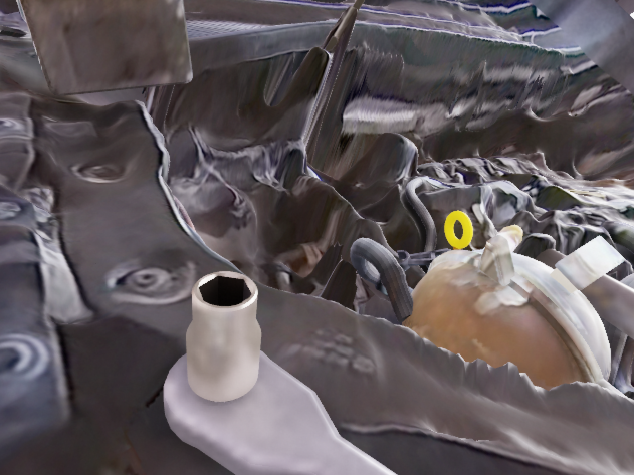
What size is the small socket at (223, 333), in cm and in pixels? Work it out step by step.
Actual size ≈ 3.9 cm
Edge pixels: (223, 271), (223, 401)
Size in pixels = 401 - 271 = 130 px
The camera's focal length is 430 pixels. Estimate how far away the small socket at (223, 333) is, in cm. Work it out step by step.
Distance from the camera = focal length × actual size / size in pixels = 430 × 3.9 / 130 = 12.9 cm
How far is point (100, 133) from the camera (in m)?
0.285
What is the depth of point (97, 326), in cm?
15.6
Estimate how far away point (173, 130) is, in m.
0.470
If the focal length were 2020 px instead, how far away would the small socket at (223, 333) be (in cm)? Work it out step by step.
Distance from the camera = focal length × actual size / size in pixels = 2020 × 3.9 / 130 = 60.6 cm
